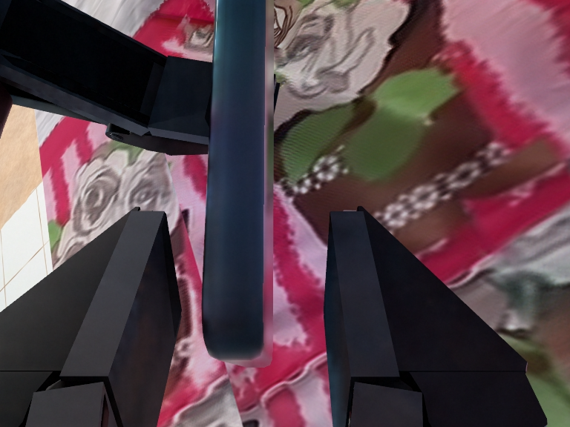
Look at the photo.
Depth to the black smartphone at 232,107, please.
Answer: Roughly 7.9 centimetres
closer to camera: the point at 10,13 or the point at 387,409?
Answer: The point at 387,409
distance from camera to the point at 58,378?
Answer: Roughly 6.5 centimetres
